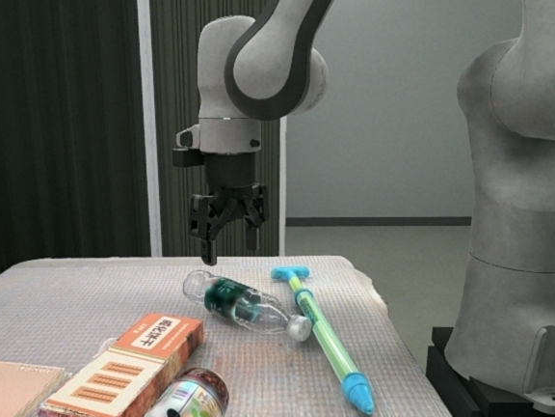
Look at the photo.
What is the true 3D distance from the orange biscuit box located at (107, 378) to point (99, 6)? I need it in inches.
Around 47.9 in, point to point.
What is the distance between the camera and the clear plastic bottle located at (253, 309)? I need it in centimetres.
65.8 cm or so.
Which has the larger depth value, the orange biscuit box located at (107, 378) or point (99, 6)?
Looks like point (99, 6).
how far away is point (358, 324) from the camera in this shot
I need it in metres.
Depth: 0.709 m.
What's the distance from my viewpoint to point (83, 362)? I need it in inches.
About 23.3 in from the camera.
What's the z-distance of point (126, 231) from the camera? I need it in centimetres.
Its depth is about 152.9 cm.
